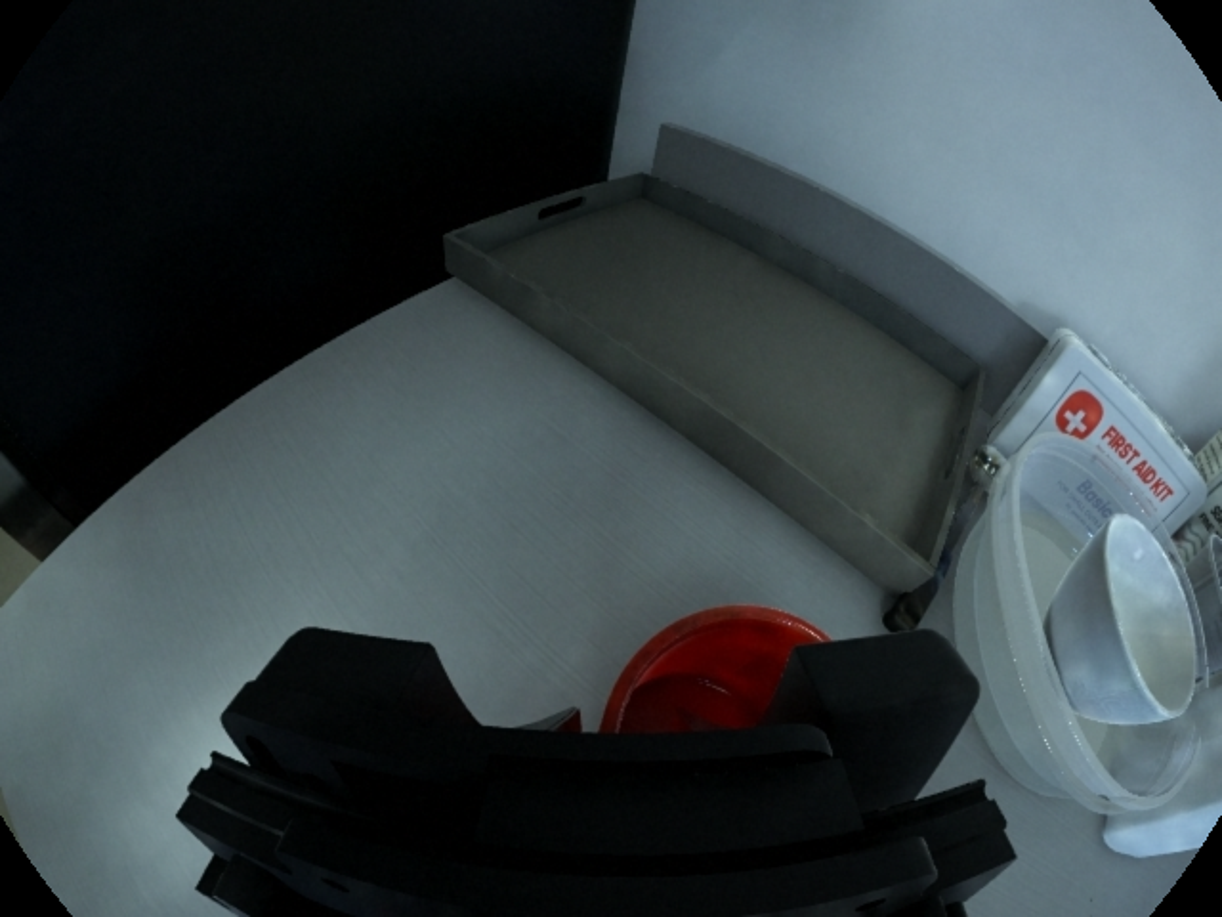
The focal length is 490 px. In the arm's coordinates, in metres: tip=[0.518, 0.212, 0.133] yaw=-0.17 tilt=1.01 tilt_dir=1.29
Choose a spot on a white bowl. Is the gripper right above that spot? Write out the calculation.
White bowl: at (1108, 618)
Where the gripper would land: (606, 731)
Error right in the picture ~ 0.238 m
Error up in the picture ~ 0.006 m
Picture right, in the arm's axes = (cos(yaw), sin(yaw)) = (cos(-0.17), sin(-0.17)) = (0.986, -0.169)
Picture up, in the arm's axes = (-sin(yaw), cos(yaw)) = (0.169, 0.986)
Move = error right * picture right + error up * picture up = 0.238 * (0.986, -0.169) + 0.006 * (0.169, 0.986) = (0.236, -0.034) m
Goal = tip + move = (0.518, 0.212) + (0.236, -0.034) = (0.754, 0.178) m
Length of the move = sqrt(0.236**2 + (-0.034)**2) = 0.238 m
Lined up (within 0.02 m)? 0.238 >= 0.02, so no
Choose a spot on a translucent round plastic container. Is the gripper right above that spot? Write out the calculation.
Translucent round plastic container: at (982, 614)
Where the gripper would land: (606, 731)
Error right in the picture ~ 0.199 m
Error up in the picture ~ 0.037 m
Picture right, in the arm's axes = (cos(yaw), sin(yaw)) = (cos(-0.17), sin(-0.17)) = (0.986, -0.169)
Picture up, in the arm's axes = (-sin(yaw), cos(yaw)) = (0.169, 0.986)
Move = error right * picture right + error up * picture up = 0.199 * (0.986, -0.169) + 0.037 * (0.169, 0.986) = (0.202, 0.003) m
Goal = tip + move = (0.518, 0.212) + (0.202, 0.003) = (0.720, 0.215) m
Length of the move = sqrt(0.202**2 + 0.003**2) = 0.202 m
Lined up (within 0.02 m)? 0.202 >= 0.02, so no
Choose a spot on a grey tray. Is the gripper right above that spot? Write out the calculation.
Grey tray: at (690, 331)
Where the gripper would land: (606, 731)
Error right in the picture ~ 0.058 m
Error up in the picture ~ 0.271 m
Picture right, in the arm's axes = (cos(yaw), sin(yaw)) = (cos(-0.17), sin(-0.17)) = (0.986, -0.169)
Picture up, in the arm's axes = (-sin(yaw), cos(yaw)) = (0.169, 0.986)
Move = error right * picture right + error up * picture up = 0.058 * (0.986, -0.169) + 0.271 * (0.169, 0.986) = (0.103, 0.257) m
Goal = tip + move = (0.518, 0.212) + (0.103, 0.257) = (0.621, 0.469) m
Length of the move = sqrt(0.103**2 + 0.257**2) = 0.277 m
Lined up (within 0.02 m)? 0.277 >= 0.02, so no
